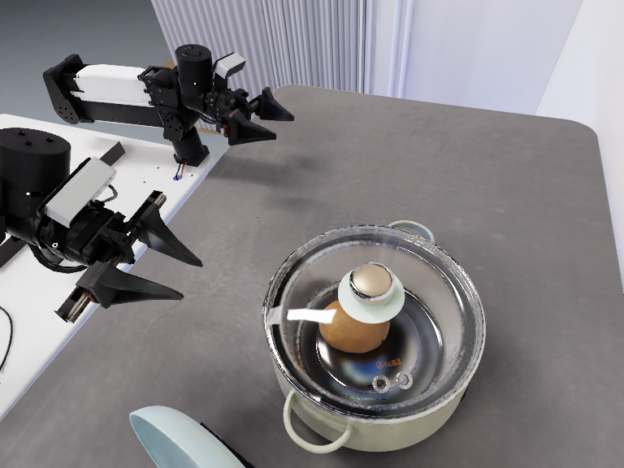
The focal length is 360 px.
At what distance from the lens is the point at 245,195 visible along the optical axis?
0.744 meters

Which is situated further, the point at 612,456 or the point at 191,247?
the point at 191,247

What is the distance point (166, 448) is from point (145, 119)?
0.619 m

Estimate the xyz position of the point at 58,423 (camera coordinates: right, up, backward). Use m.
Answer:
(-0.338, -0.252, -0.482)

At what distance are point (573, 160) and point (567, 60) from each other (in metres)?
0.684

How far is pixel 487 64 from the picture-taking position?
142.8 cm

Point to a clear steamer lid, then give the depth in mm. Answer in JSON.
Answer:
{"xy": [406, 312], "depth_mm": 370}

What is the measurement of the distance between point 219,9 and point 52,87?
1172mm

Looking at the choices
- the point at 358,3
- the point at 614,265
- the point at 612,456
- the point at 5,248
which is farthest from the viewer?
the point at 358,3

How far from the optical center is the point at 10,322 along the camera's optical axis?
1.897 ft

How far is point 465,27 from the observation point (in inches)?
53.65

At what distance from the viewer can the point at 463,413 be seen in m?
0.449

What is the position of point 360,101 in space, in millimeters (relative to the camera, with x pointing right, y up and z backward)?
(126, 346, -943)

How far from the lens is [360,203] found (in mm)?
701

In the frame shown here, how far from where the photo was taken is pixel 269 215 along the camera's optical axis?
0.700m

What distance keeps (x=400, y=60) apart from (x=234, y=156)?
1.059m

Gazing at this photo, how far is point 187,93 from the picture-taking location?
26.12 inches

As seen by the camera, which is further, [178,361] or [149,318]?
[149,318]
